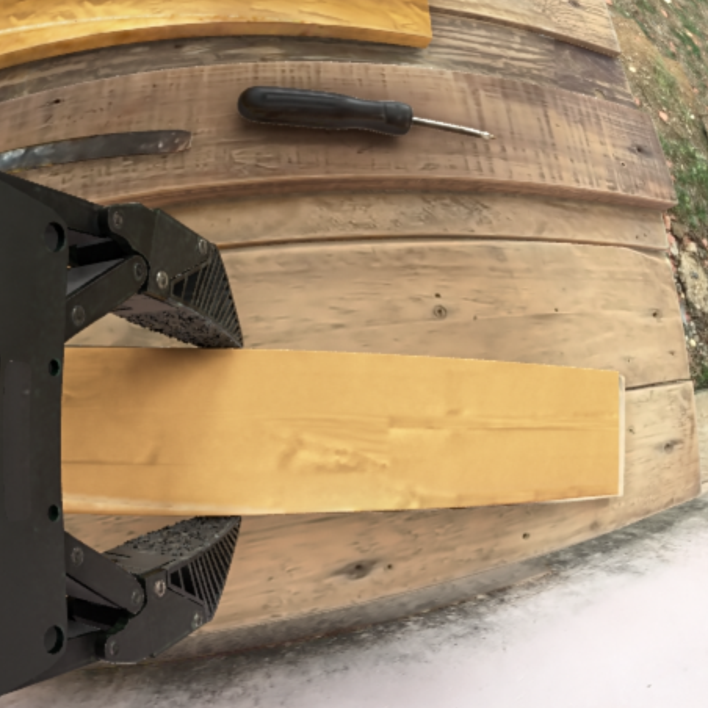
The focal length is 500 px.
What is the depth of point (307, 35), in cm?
23.8
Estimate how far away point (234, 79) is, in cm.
21.3
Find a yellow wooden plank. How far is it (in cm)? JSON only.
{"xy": [182, 11], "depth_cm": 20.1}
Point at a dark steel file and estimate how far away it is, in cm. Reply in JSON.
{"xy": [83, 143], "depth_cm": 18.4}
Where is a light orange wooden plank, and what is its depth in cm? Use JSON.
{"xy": [132, 448], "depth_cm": 16.4}
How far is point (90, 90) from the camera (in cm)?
18.7
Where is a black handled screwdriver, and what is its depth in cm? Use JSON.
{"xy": [271, 105], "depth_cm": 20.3}
